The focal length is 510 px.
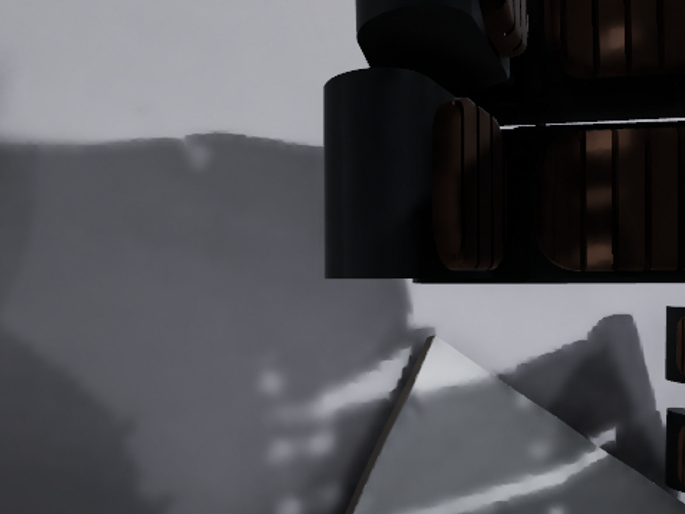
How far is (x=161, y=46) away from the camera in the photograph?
0.397 feet

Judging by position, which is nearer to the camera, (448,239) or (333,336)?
(448,239)

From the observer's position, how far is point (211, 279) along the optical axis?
4.33 inches

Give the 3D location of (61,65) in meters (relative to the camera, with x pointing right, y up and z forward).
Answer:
(-0.060, 0.041, 0.112)

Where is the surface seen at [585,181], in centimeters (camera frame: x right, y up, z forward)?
(3.0, 0.9, 6.4)

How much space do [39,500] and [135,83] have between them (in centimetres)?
8.6

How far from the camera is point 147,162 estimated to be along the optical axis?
11.2 cm

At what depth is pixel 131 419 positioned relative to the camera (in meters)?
0.10

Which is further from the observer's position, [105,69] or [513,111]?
[105,69]

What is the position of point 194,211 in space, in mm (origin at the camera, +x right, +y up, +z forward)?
(-32, 10, 113)

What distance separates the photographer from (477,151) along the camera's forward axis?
0.176 ft

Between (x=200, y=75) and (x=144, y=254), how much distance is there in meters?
0.05

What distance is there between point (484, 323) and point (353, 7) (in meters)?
0.09

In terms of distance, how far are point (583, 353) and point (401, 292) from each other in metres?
0.06

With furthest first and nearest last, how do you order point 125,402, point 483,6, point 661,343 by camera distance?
point 661,343 → point 125,402 → point 483,6

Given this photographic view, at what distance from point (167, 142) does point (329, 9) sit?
0.06 metres

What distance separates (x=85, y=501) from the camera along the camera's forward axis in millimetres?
91

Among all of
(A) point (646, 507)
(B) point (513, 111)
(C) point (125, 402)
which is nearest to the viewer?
(B) point (513, 111)

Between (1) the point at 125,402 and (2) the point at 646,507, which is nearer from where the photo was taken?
(1) the point at 125,402

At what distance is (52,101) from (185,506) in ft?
0.28

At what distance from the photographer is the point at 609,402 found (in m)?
0.14

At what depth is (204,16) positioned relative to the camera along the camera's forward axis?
12.7 centimetres

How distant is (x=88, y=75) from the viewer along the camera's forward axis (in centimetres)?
11.3
